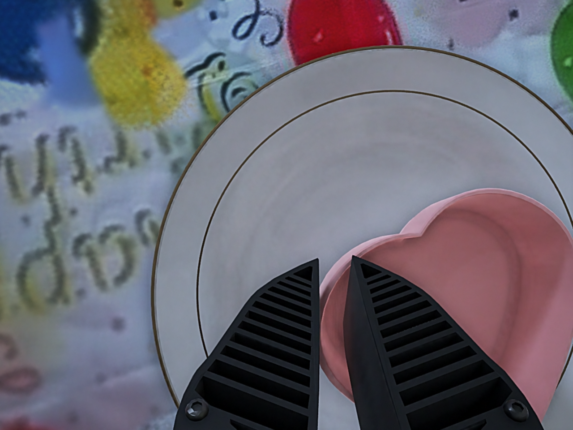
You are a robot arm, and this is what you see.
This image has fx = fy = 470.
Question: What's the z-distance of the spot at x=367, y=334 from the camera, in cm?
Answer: 9.5cm

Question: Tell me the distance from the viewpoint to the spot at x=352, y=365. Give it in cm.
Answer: 11.0cm

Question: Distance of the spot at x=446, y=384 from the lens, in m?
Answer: 0.086m

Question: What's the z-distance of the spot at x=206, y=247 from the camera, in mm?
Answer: 143mm

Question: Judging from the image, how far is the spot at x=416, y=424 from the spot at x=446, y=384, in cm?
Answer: 1.0cm

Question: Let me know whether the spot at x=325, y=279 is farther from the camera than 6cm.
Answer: yes

